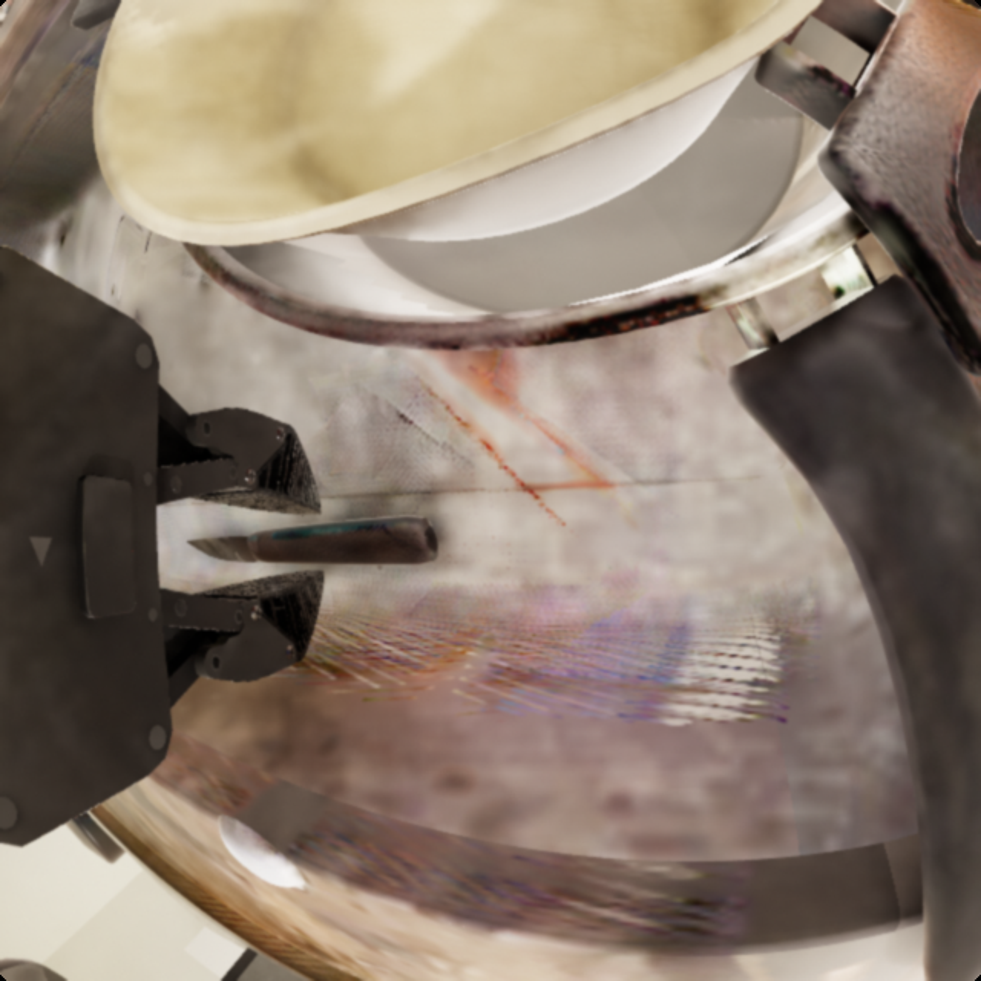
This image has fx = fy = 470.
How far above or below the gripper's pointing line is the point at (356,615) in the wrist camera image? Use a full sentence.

Seen from the wrist camera, the point at (356,615) sits off the gripper axis vertically, at 33 millimeters down.

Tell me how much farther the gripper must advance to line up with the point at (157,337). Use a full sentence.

Along the gripper's pointing direction, the point at (157,337) lies ahead of the fingertips by 14 millimeters.

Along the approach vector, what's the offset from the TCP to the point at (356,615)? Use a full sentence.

The remaining forward travel before the fingers are even with the point at (356,615) is 9 millimeters.

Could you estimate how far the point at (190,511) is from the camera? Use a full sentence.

The z-distance from the camera to the point at (190,511) is 253 millimeters.

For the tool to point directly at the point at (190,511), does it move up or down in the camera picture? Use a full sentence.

In the gripper's camera frame, the direction toward the point at (190,511) is up.

